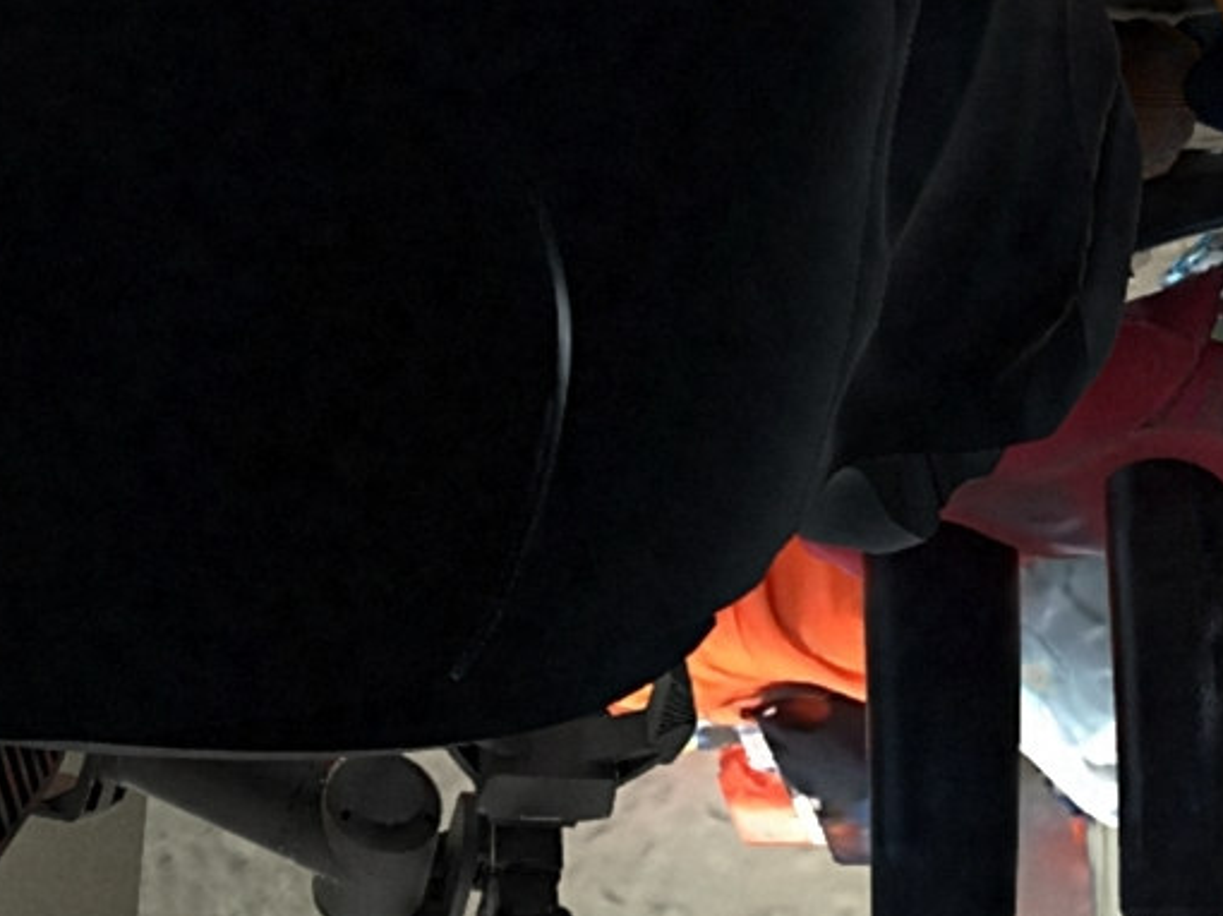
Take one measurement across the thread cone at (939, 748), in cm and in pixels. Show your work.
Physical size: about 7.7 cm
Edges: (865, 748), (1021, 748)
Size in pixels = 1021 - 865 = 156 px
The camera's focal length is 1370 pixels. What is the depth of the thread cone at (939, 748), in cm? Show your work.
Depth = focal length * physical size / size in pixels = 1370 * 7.7 / 156 = 67.6 cm
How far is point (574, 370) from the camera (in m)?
0.143
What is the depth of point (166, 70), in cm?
10.6
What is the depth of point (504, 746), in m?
0.766
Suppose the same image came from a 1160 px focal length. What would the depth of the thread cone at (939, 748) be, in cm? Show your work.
Depth = focal length * physical size / size in pixels = 1160 * 7.7 / 156 = 57.3 cm
